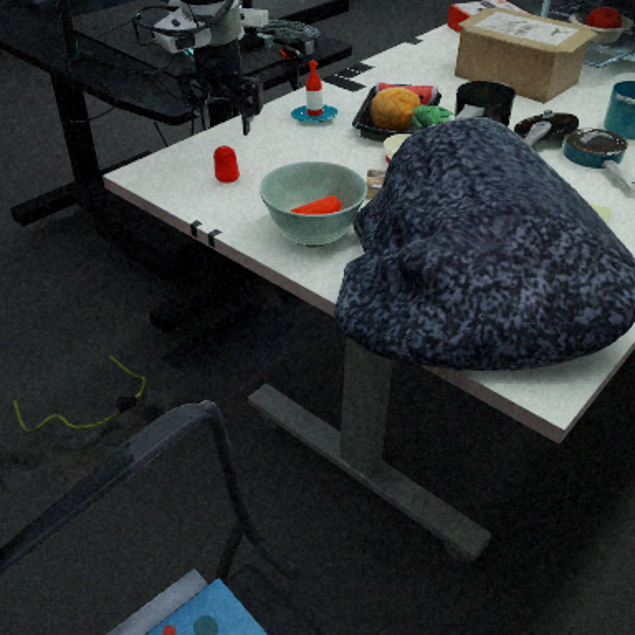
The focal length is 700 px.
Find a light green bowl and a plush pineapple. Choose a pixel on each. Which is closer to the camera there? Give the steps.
Light green bowl: pixel (296, 192), depth ≈ 114.7 cm
Plush pineapple: pixel (386, 106), depth ≈ 137.7 cm
Comparison: 114.7 < 137.7
Closer: light green bowl
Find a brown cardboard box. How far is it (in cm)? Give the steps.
Location: (528, 60)
Edges: (460, 41), (581, 68)
Span in pixels = sqrt((581 - 460)^2 + (68 - 41)^2) = 124 px
Physical span ≈ 28.1 cm
Distance from the camera = focal length * physical span / span in pixels = 700 * 28.1 / 124 = 158.6 cm
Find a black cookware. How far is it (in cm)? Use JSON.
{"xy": [553, 126], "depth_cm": 135.1}
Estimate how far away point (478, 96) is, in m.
1.426
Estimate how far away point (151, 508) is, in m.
1.635
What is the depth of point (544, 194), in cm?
91.4
